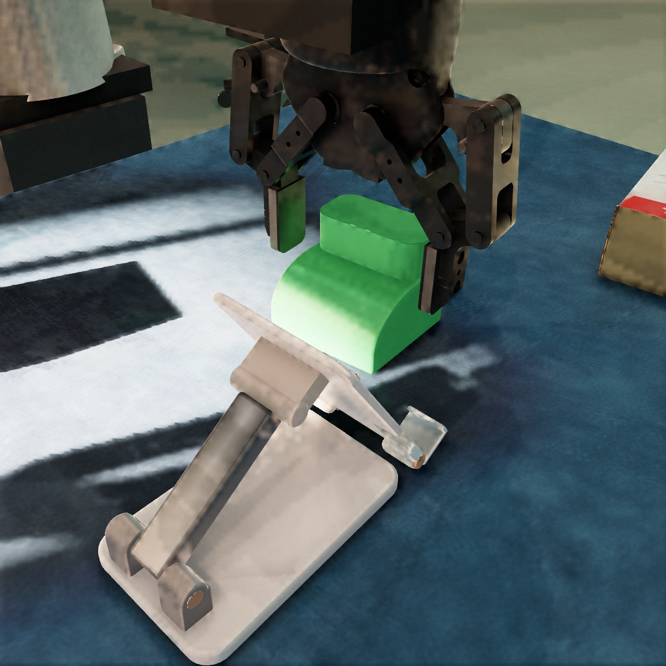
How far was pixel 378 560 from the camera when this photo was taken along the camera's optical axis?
285 millimetres

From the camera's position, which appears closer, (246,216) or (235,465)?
(235,465)

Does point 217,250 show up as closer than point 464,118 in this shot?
No

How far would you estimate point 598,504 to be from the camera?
1.012 ft

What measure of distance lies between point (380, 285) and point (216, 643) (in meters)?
0.188

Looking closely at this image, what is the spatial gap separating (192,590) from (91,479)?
9.3 cm

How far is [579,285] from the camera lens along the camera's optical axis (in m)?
0.442

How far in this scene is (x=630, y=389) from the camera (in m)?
0.367

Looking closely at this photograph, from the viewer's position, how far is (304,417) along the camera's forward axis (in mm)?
262

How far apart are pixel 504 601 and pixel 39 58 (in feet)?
1.856

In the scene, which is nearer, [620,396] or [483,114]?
[483,114]

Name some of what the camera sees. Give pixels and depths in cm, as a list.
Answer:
- stand (295,518): 29.0 cm

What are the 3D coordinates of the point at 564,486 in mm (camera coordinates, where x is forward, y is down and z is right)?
(316, 64, 97)

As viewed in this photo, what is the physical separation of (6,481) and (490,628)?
20.1 cm

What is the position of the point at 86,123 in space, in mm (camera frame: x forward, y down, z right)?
(668, -185, -218)

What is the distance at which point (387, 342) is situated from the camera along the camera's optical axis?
0.372 metres

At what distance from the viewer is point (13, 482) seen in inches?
12.33

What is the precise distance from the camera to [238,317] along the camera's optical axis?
0.888 ft
